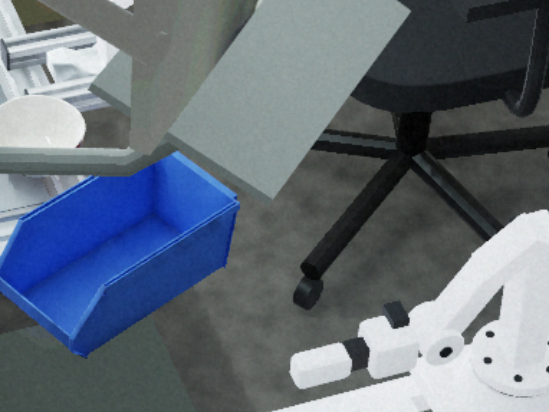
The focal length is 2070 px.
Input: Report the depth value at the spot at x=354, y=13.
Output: Estimated at 2.17 m.
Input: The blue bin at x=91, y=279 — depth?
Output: About 2.34 m from the camera.
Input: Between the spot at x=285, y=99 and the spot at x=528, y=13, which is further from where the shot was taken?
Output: The spot at x=528, y=13 lies farther out.
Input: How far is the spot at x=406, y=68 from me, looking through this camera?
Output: Estimated at 3.09 m.
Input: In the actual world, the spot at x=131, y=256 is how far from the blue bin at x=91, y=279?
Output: Close to 0.06 m.
